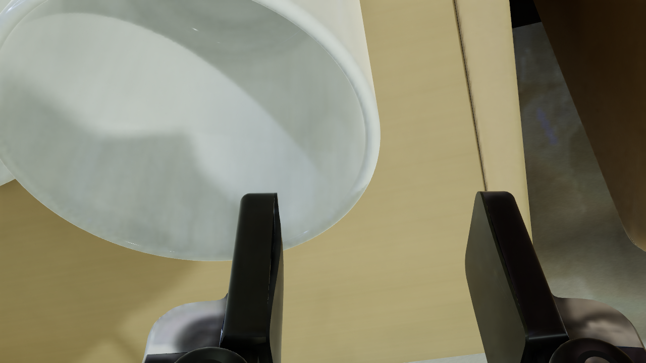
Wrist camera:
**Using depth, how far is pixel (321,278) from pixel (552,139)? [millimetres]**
515 mm

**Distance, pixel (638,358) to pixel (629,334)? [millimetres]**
5 mm

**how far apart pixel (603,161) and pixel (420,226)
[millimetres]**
219 mm

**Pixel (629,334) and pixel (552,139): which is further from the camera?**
Pixel (552,139)

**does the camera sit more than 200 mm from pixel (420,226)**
Yes

